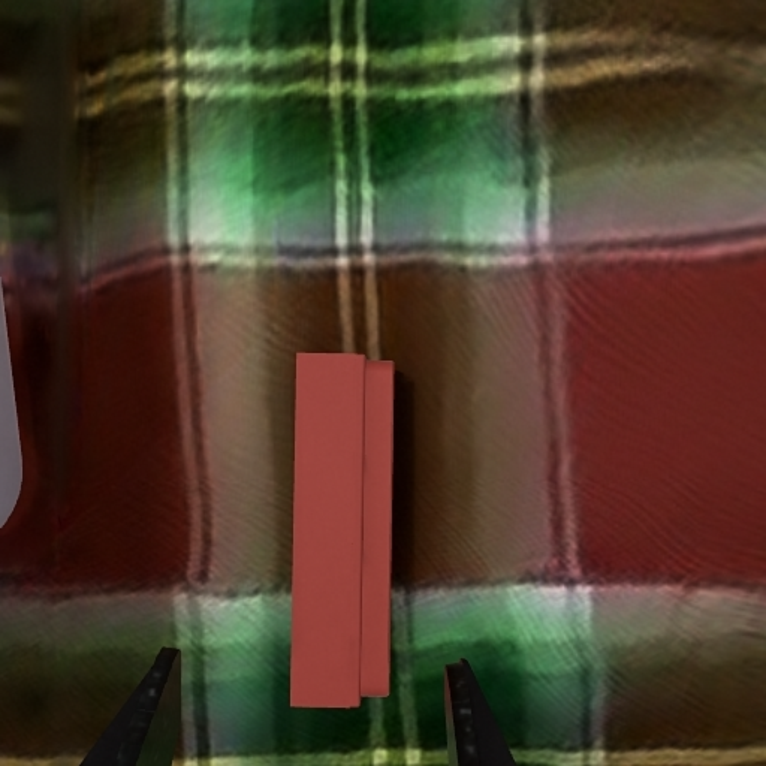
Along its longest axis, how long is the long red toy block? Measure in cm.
6.7cm
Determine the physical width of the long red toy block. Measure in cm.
1.9cm
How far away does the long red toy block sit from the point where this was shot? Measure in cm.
14.9cm
